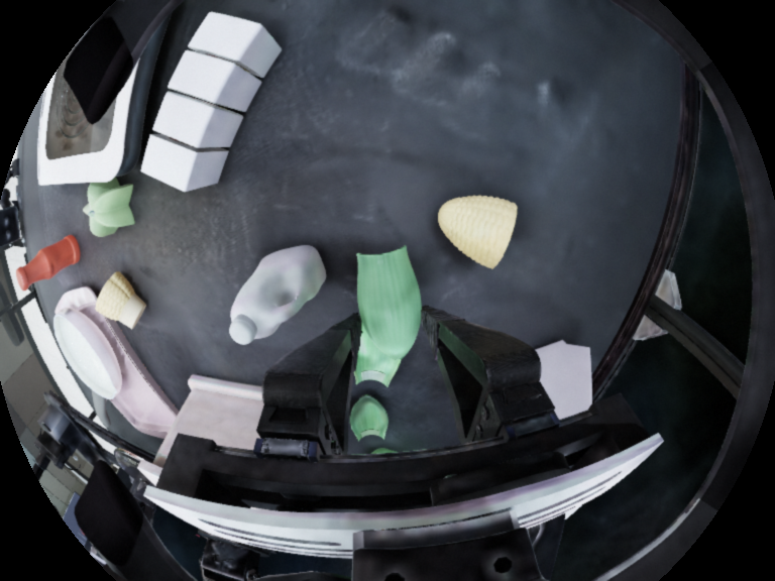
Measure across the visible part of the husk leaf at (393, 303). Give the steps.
Real span ~ 3.3 cm
Edges: (359, 309), (420, 299)
Apparent span = sqrt((420 - 359)**2 + (309 - 299)**2) = 62 px
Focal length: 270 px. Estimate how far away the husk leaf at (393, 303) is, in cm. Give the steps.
Depth = focal length * real span / apparent span = 270 * 3.3 / 62 = 14.4 cm
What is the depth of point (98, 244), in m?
0.141
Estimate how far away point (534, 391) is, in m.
0.074
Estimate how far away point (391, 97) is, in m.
0.123
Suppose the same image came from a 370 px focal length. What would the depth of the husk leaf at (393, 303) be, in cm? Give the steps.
Depth = focal length * real span / apparent span = 370 * 3.3 / 62 = 19.7 cm
